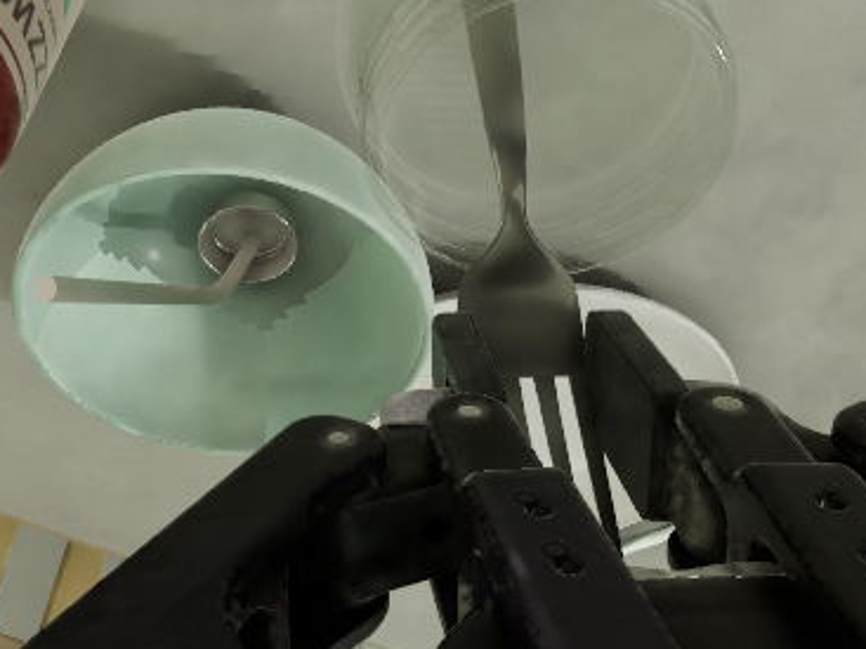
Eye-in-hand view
Query: Lateral shift needed to align the end effector with the silver utensil at x=241, y=223? Measure in centimetres. Positive means left.
Result: 7.0
Query: In the approach direction, what's the distance between the fingertips and the silver utensil at x=241, y=223? Measure in centimetres.
Result: 17.7
